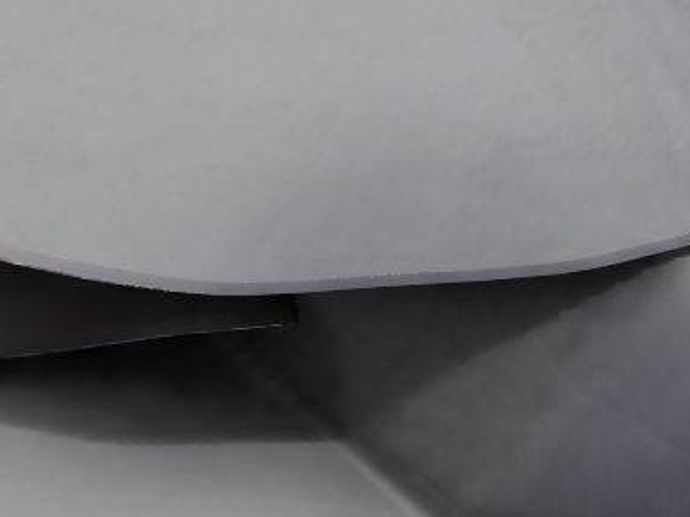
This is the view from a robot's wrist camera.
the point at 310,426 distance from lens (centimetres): 21.0
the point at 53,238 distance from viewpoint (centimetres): 17.9
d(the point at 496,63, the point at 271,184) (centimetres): 2.8
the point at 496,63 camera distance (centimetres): 18.8
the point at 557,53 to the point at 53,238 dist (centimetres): 5.7
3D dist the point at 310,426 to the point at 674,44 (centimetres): 6.1
